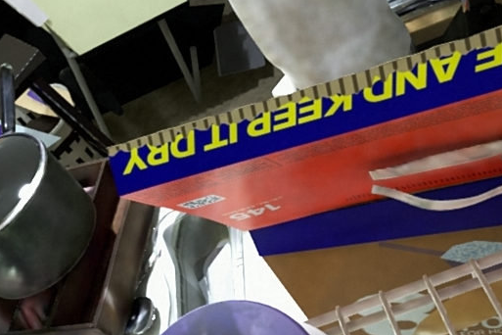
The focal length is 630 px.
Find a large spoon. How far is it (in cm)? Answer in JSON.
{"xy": [141, 314], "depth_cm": 80.1}
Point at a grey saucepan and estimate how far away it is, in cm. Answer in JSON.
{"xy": [66, 225], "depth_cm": 78.8}
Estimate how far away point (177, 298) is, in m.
0.81
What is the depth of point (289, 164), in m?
0.31
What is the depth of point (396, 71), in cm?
26.0
